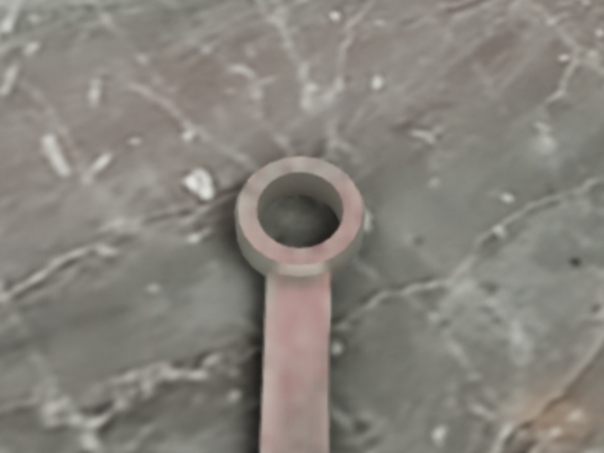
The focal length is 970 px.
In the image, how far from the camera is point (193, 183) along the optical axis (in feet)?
0.45

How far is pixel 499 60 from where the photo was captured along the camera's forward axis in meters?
0.15

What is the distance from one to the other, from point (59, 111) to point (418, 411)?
0.07 meters

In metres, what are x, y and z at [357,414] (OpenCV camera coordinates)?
(0.007, 0.024, 0.121)

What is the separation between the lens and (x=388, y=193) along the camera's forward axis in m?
0.14

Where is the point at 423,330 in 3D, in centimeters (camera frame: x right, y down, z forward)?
(1.6, 1.4, 12.6)

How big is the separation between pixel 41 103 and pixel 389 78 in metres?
0.05

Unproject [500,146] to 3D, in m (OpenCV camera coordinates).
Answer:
(0.028, -0.011, 0.139)

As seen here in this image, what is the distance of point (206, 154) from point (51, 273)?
1.09 inches

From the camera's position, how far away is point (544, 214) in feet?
0.44

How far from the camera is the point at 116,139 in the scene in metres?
0.14

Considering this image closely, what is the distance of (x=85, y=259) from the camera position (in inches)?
5.12

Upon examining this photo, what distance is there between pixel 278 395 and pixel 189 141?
0.04 m

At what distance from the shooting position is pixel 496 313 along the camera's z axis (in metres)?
0.13

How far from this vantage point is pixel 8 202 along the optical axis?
0.13 meters

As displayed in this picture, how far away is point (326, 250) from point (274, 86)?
32 mm

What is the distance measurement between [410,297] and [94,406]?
43 millimetres

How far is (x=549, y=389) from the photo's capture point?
0.12 metres
